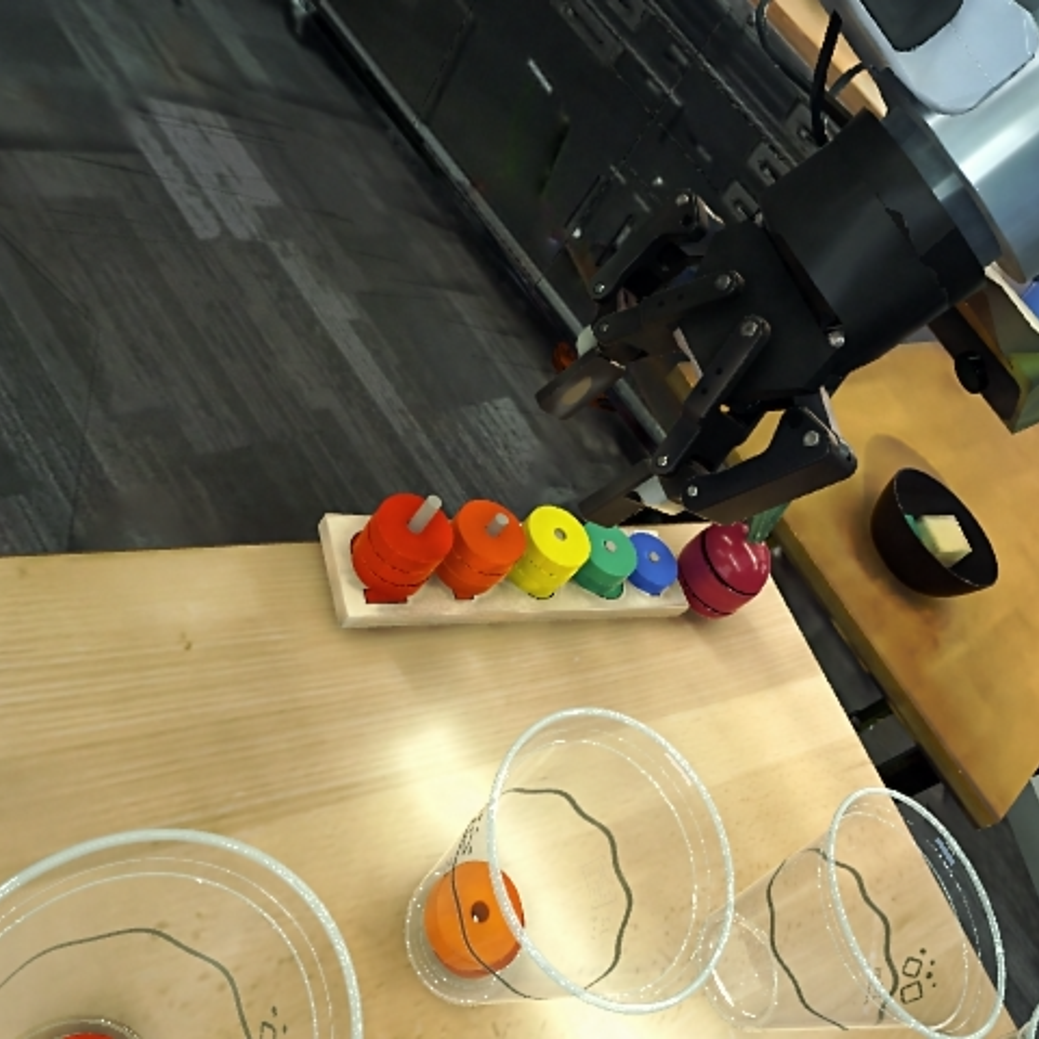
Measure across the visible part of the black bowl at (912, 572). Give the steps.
Actual span ≈ 15.7 cm
Edges: (881, 491), (980, 590)
Span in the image = √((980 − 881)² + (590 − 491)²) = 140 px
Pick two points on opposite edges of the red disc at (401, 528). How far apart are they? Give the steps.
Actual span ≈ 3.6 cm
Edges: (376, 510), (443, 558)
Span in the image = √((443 − 376)² + (558 − 510)²) = 82 px
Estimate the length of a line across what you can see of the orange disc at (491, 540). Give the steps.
Actual span ≈ 3.6 cm
Edges: (461, 510), (515, 564)
Span in the image = √((515 − 461)² + (564 − 510)²) = 76 px
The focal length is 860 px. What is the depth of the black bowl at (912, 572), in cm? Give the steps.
Distance = focal length × actual span ÷ span in the image = 860 × 15.7 ÷ 140 = 96.4 cm
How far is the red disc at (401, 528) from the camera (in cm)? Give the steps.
Distance = focal length × actual span ÷ span in the image = 860 × 3.6 ÷ 82 = 37.8 cm
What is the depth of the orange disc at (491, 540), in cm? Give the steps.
Distance = focal length × actual span ÷ span in the image = 860 × 3.6 ÷ 76 = 40.7 cm
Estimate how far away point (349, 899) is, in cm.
32.4
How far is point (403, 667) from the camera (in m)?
0.394
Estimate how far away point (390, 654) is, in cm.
39.4
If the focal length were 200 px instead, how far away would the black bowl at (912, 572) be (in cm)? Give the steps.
Distance = focal length × actual span ÷ span in the image = 200 × 15.7 ÷ 140 = 22.4 cm
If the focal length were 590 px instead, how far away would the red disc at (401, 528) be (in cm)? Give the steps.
Distance = focal length × actual span ÷ span in the image = 590 × 3.6 ÷ 82 = 25.9 cm
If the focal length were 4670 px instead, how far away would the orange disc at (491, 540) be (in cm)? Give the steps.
Distance = focal length × actual span ÷ span in the image = 4670 × 3.6 ÷ 76 = 221.2 cm
